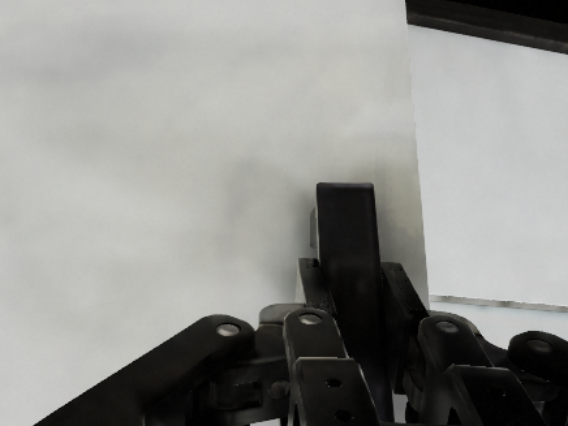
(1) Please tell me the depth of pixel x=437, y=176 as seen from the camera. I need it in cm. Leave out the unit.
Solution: 30.3
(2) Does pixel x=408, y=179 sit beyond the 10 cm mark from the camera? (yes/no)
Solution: yes
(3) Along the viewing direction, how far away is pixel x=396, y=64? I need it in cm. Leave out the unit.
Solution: 21.5
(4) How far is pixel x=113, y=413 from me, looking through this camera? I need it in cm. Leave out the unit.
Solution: 9.0
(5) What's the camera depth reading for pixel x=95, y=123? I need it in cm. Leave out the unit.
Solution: 20.7
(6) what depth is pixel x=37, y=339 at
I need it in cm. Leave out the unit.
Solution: 17.8
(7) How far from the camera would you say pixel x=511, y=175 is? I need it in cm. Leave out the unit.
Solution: 31.6
